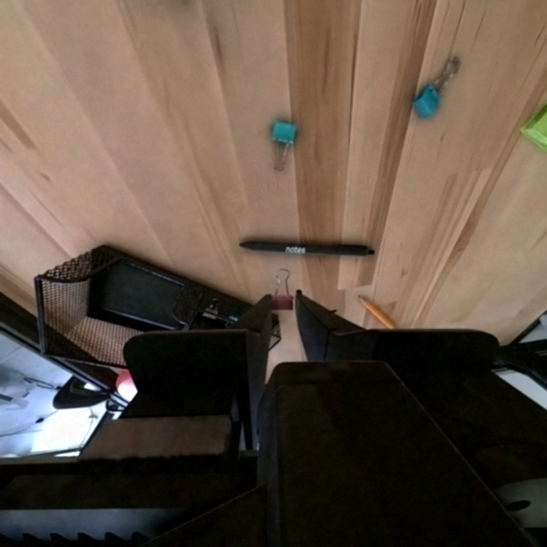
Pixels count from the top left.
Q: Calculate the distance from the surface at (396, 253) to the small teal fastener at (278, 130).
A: Approx. 6.8 in.
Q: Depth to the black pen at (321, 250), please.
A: Approx. 6.3 in.
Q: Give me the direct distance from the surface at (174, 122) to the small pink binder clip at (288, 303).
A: Approx. 5.8 in.
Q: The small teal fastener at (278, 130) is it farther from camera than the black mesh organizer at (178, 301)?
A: No.
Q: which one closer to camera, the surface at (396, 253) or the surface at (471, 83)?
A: The surface at (471, 83).
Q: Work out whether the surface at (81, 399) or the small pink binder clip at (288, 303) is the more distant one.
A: The surface at (81, 399).
